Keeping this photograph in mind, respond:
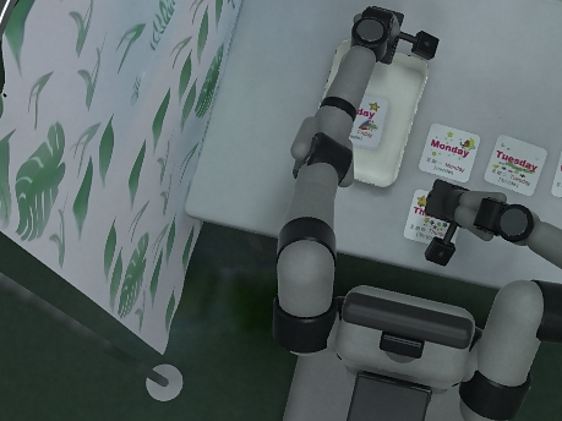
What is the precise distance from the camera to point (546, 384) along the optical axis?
2.979 metres

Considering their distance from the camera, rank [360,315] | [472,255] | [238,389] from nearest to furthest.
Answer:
[360,315] → [472,255] → [238,389]

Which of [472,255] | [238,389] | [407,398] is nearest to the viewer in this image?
[407,398]

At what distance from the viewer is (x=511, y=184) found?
234.3cm

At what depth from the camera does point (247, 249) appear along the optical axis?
311.3cm

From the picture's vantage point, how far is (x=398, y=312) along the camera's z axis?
1.675 meters

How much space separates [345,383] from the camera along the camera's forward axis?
111.02 inches

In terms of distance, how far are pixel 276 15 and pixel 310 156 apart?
0.580 metres

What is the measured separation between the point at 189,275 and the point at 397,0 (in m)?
0.992

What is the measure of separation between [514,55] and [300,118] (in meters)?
0.438

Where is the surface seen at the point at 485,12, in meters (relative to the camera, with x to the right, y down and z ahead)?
(0.405, -0.392, 2.431)

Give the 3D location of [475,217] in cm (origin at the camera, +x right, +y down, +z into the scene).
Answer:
(33.1, 1.1, 208.8)

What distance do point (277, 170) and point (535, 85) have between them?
530 mm

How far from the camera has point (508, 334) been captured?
175.5 centimetres

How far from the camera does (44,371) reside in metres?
3.077

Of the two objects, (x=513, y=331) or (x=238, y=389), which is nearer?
(x=513, y=331)

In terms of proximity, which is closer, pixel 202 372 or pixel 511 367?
pixel 511 367

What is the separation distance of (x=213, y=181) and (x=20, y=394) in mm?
990

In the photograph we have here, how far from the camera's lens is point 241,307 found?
307.9 cm

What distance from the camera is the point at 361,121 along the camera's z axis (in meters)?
2.384

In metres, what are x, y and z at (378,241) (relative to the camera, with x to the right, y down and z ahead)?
(0.186, 0.059, 2.338)

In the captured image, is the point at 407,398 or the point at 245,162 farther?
the point at 245,162

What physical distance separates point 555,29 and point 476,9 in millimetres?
159
